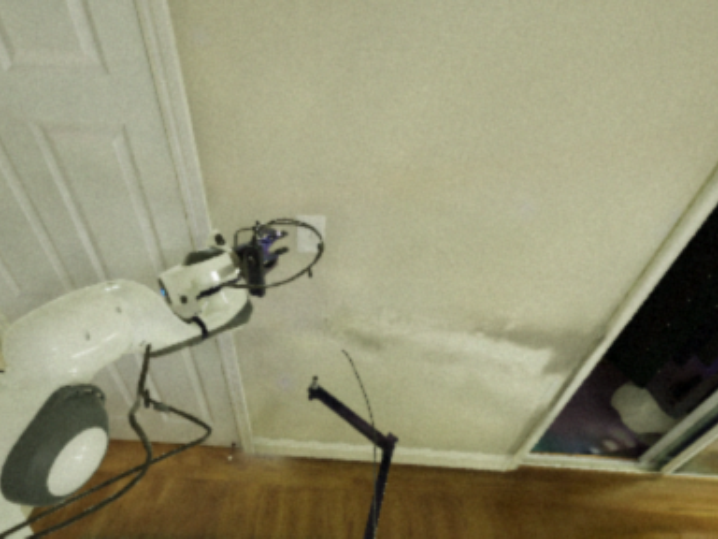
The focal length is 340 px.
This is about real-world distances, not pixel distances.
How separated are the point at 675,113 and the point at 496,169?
15.22 inches

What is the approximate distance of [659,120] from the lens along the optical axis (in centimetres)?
88.5

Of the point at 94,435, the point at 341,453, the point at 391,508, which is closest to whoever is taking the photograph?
the point at 94,435

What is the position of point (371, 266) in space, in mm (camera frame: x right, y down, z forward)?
(27, -9, 1095)

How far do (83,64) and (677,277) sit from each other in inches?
75.00

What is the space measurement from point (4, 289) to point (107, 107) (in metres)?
0.86

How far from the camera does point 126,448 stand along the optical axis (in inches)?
66.48

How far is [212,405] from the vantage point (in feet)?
5.02

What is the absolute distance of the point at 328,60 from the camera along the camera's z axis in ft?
2.50

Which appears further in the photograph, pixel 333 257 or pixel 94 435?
pixel 333 257

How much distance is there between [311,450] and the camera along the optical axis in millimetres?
1738

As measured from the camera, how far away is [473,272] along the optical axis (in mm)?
1124

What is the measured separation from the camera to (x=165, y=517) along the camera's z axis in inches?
58.24

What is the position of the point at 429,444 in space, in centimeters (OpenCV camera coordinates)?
(32.3, 85.4, 173.4)

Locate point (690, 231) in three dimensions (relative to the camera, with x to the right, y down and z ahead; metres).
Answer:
(0.891, -0.105, 1.054)

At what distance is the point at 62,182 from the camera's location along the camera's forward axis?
2.927 ft

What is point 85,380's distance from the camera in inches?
15.15

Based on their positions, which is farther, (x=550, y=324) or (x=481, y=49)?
(x=550, y=324)

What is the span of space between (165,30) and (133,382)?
1.38 m

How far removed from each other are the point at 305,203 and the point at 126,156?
499 mm

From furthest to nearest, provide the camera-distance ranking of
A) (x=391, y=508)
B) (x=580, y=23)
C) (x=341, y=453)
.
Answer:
(x=341, y=453)
(x=391, y=508)
(x=580, y=23)

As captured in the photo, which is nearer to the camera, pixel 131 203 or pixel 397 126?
pixel 397 126

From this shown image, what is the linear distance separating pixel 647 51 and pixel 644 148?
0.22 metres
